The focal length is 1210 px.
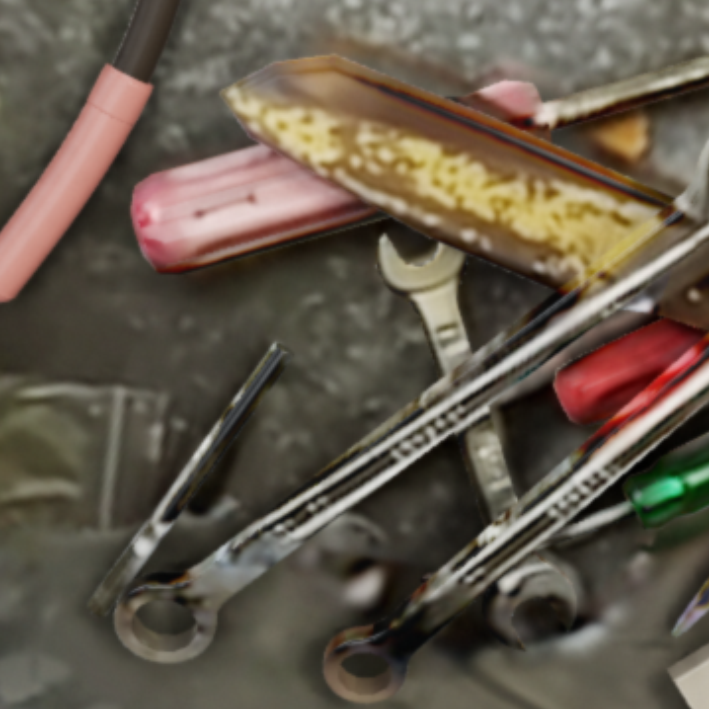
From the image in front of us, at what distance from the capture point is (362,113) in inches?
11.58

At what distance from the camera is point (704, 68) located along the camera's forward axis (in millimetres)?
316

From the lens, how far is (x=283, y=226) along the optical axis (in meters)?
0.313

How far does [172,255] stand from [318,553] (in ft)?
0.340

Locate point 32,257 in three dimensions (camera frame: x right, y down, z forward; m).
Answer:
(-0.088, -0.026, 0.326)

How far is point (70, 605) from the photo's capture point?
14.30 inches

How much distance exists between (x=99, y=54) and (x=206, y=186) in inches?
2.06

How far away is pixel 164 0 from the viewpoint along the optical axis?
31.1cm

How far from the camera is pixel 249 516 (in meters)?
0.359

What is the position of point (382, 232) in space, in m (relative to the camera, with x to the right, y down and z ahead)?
(0.008, -0.034, 0.338)

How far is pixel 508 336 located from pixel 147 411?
0.108m

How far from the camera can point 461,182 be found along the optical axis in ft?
0.986

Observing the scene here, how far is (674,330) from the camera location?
0.334m

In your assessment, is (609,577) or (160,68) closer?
(160,68)

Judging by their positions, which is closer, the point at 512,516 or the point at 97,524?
the point at 512,516

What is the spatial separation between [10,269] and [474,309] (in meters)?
0.129

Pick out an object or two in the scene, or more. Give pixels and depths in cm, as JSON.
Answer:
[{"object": "ring spanner", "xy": [702, 364], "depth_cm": 31.1}]
